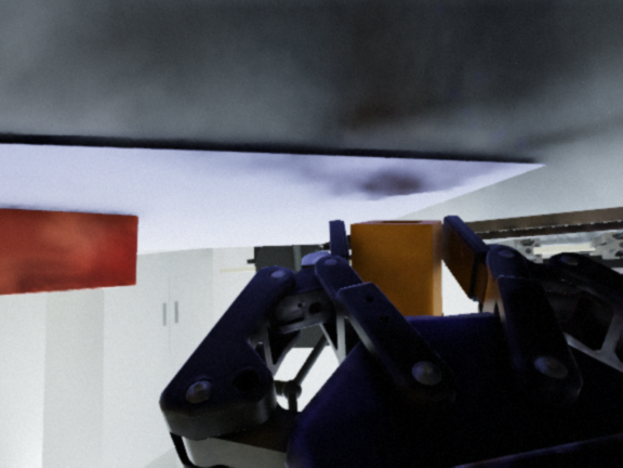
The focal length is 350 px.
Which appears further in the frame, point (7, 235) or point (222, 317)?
point (7, 235)

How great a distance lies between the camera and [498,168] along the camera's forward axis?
0.127 metres

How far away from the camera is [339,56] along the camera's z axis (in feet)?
0.199

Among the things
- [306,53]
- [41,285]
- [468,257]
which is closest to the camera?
[306,53]

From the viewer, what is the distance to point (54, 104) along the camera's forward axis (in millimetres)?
74

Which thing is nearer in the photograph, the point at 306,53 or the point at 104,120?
the point at 306,53

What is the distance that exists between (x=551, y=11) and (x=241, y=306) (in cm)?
9.4

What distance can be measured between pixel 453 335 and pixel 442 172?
0.215 feet

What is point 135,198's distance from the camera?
0.487ft

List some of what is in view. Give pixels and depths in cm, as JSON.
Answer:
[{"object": "red hollow block", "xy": [87, 251], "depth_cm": 16.7}]

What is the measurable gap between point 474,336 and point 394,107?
0.061 m

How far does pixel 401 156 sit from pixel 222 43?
75mm

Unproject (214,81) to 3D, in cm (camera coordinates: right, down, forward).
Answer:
(-1.8, -2.9, 6.7)

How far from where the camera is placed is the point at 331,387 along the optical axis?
0.077 m

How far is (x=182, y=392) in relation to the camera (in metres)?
0.076

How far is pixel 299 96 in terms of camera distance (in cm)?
7.4

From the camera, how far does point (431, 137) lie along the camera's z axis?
100 millimetres

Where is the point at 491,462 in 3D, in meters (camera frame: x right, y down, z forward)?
(0.021, 0.027, 0.040)
